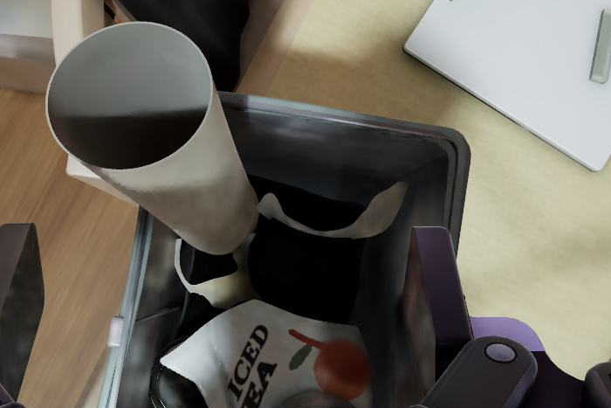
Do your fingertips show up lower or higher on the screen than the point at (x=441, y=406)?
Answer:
In the camera image, the fingertips appear higher than the point at (x=441, y=406).
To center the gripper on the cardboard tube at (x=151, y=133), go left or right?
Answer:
Confirmed: left.
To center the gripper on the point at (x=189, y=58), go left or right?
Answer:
Confirmed: left.
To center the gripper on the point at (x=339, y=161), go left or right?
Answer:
Confirmed: right.
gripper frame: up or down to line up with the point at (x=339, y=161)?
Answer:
In the end effector's frame, the vertical direction toward the point at (x=339, y=161) is down.
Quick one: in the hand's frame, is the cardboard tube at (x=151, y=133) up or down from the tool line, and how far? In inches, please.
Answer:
The TCP, moving up or down in the gripper frame to center on the cardboard tube at (x=151, y=133), needs to go 2.2 inches down.
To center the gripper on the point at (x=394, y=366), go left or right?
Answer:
Confirmed: right.
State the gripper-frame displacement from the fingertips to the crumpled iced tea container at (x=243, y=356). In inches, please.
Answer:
Move the gripper 0.3 inches right, 8.0 inches down and 7.6 inches forward.
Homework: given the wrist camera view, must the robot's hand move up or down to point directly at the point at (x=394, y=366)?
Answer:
That's a move down.
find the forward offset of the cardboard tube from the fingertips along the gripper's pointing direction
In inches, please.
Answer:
About 6.5 inches.
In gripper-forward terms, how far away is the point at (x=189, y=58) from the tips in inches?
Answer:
Approx. 3.5 inches.
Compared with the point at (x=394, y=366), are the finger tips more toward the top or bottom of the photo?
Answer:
The finger tips are nearer the top of the photo than the point at (x=394, y=366).
